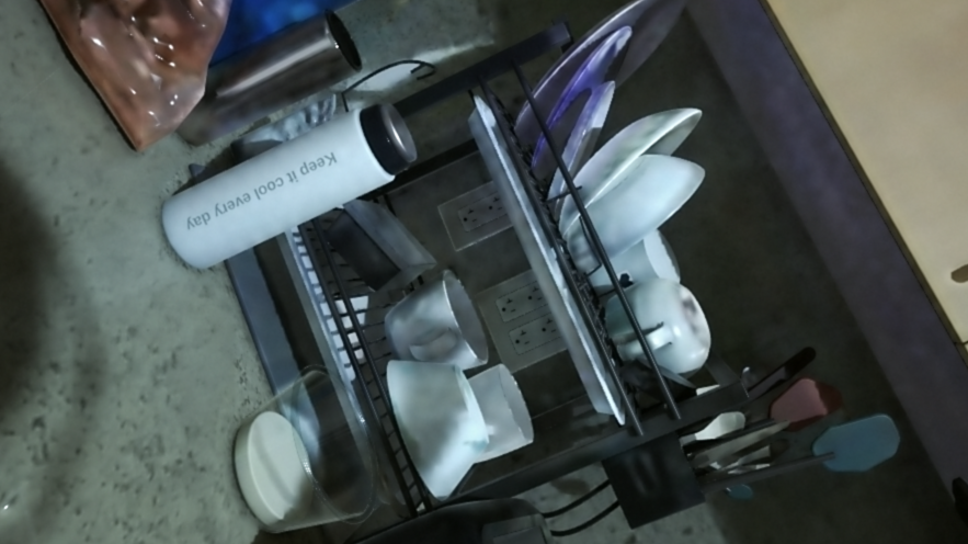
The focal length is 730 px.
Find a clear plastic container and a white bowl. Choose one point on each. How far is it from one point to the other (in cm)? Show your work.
Clear plastic container: at (320, 482), depth ≈ 65.6 cm
White bowl: at (448, 403), depth ≈ 69.8 cm
Offset across the image ≈ 12.5 cm
Depth offset = 69.8 − 65.6 = 4.2 cm
Total distance = √(offset across the image² + depth offset²) = √(12.5² + 4.2²) = 13.2 cm
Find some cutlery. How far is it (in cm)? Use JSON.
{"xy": [714, 456], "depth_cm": 69.2}
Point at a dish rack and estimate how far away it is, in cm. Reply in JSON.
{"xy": [551, 38], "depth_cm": 70.6}
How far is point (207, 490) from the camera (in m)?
0.544
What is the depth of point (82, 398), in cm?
47.0
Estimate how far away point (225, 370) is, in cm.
63.3
